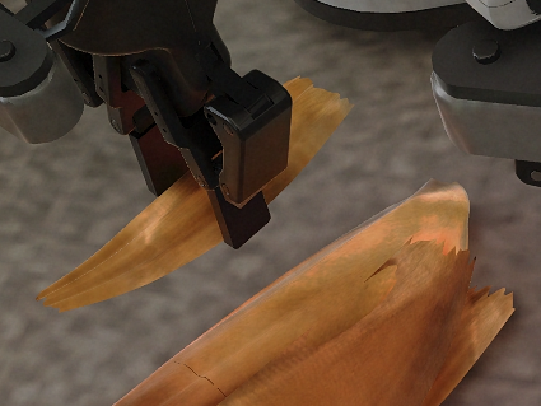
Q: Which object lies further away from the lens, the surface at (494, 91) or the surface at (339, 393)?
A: surface at (339, 393)
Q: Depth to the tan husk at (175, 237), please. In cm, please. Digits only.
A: 112.9
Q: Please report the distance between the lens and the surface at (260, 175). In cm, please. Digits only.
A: 106.2
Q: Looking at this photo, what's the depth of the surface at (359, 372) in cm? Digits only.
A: 115.4
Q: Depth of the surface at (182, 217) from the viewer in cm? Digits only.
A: 113.0
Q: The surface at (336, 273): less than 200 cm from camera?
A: yes
